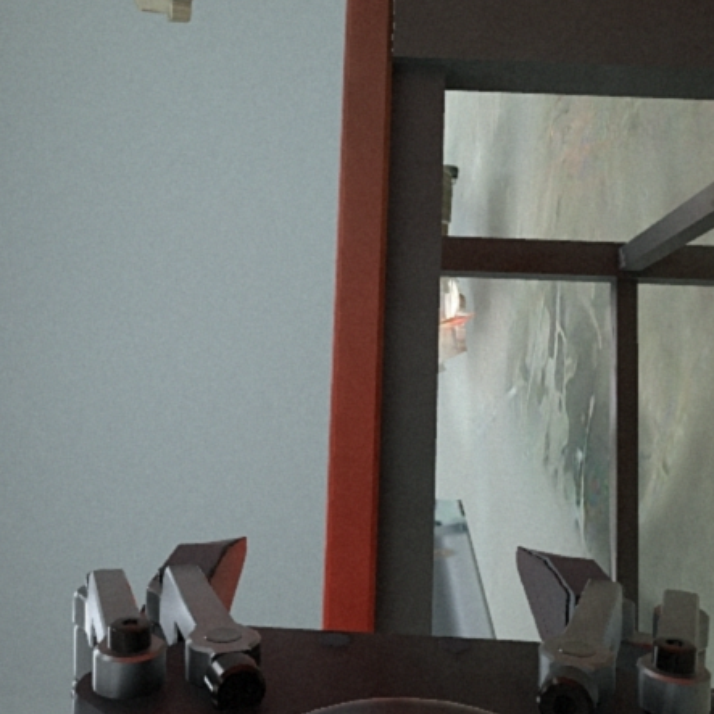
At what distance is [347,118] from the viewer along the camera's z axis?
0.911 ft

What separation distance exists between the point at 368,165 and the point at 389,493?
0.105 meters

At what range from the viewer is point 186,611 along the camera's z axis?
0.140 meters

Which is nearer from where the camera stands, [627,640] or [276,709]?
[276,709]

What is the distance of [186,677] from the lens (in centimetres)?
12.6

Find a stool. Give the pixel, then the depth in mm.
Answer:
(598, 55), 280 mm

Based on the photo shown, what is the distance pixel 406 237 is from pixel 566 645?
172 millimetres

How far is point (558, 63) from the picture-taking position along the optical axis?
0.280 meters

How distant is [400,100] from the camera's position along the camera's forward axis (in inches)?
11.16

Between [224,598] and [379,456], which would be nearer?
[224,598]

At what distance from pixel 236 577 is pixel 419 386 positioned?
0.291ft

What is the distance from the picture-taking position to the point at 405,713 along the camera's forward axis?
0.305ft

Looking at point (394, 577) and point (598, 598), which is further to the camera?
point (394, 577)

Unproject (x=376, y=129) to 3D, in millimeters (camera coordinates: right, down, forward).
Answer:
(6, -74, 277)

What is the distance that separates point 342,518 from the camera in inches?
10.47

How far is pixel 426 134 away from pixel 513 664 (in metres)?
0.190

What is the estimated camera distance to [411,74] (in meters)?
0.284

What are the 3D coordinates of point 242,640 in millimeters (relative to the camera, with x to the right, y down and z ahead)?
(-17, 41, 126)
